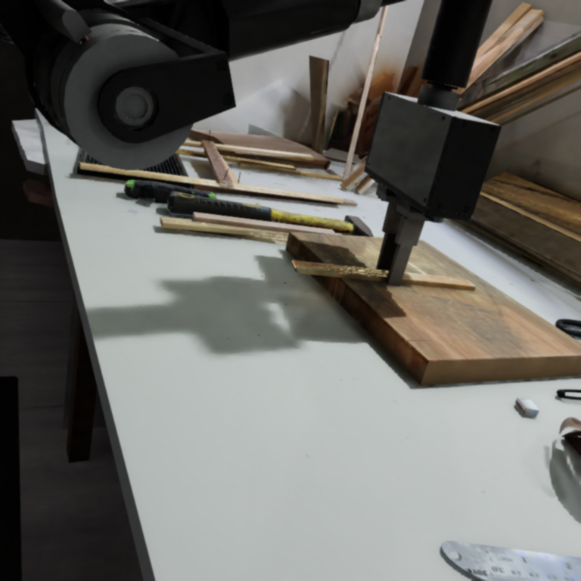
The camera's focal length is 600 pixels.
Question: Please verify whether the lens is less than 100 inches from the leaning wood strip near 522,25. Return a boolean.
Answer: True

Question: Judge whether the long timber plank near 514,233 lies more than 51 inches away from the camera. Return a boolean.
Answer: False

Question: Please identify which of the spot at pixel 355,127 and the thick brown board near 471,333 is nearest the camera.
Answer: The thick brown board near 471,333

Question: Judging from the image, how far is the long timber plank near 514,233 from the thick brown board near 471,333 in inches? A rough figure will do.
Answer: 17 inches

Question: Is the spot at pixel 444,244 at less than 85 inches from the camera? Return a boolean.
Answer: True

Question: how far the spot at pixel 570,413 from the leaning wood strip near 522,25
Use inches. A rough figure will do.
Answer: 32 inches

